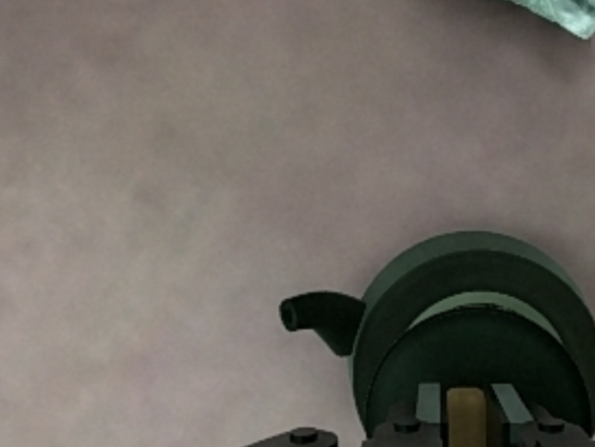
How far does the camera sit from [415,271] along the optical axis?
206mm

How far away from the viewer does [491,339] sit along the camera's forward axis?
0.159 meters

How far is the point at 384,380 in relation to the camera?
0.547ft

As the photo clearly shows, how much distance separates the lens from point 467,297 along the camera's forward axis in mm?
199

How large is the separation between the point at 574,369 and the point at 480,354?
0.98 inches

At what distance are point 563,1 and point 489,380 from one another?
0.497 ft

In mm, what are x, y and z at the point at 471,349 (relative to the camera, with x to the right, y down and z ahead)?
(45, 33, 159)

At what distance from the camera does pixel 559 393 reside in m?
0.154

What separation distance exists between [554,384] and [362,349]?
2.74 inches

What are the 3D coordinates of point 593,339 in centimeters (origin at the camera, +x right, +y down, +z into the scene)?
(9.6, 3.8, 19.2)

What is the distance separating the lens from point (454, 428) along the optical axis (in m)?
0.149

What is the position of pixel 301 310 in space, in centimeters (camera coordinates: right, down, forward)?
(0.2, 2.8, 20.9)

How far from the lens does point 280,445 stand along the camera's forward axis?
0.111m

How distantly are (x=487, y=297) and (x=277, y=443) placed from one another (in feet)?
0.351

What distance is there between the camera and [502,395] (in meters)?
0.140

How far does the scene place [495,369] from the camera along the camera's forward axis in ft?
0.515
